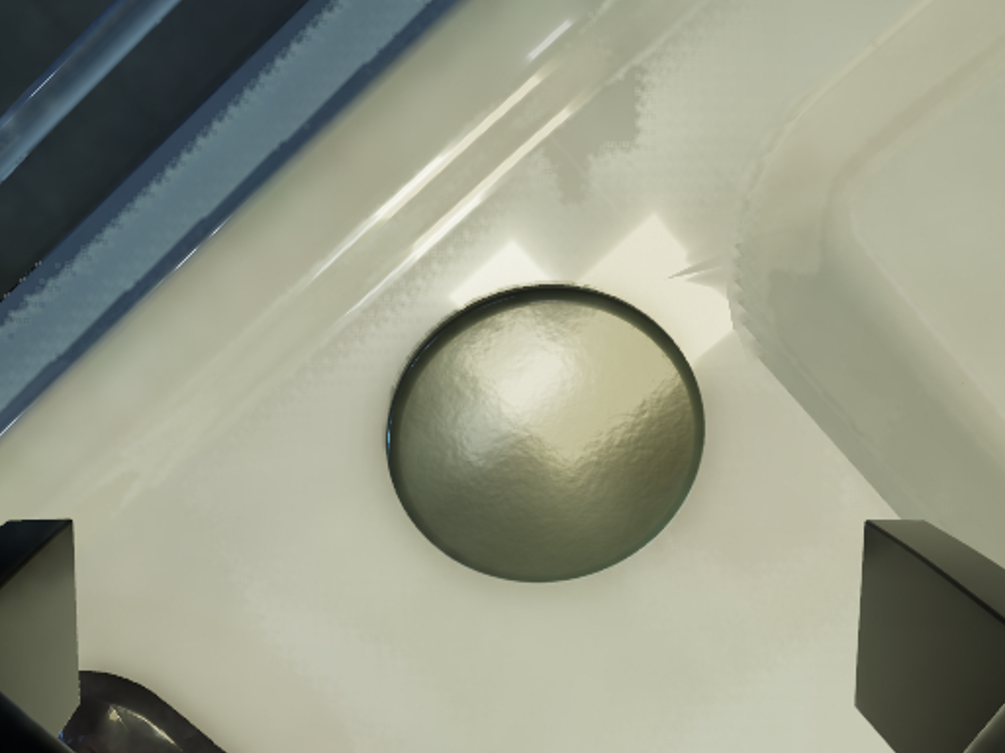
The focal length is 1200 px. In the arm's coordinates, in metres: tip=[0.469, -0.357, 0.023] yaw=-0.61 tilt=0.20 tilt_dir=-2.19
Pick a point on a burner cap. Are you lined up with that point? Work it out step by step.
Burner cap: pixel (494, 422)
Spot straight below the gripper: (445, 311)
Error right in the picture ≈ 0.010 m
Error up in the picture ≈ -0.023 m
Picture right, in the arm's axes = (cos(yaw), sin(yaw)) = (cos(-0.61), sin(-0.61)) = (0.820, -0.573)
Picture up, in the arm's axes = (-sin(yaw), cos(yaw)) = (0.573, 0.820)
Move = error right · picture right + error up · picture up = 0.010 · (0.820, -0.573) + (-0.023) · (0.573, 0.820) = (-0.005, -0.025) m
New position = tip + move = (0.469, -0.357) + (-0.005, -0.025) = (0.464, -0.382) m
Distance to move = √((-0.005)² + (-0.025)²) = 0.025 m
Lined up (within 0.02 m)? 0.025 ≥ 0.02, so no
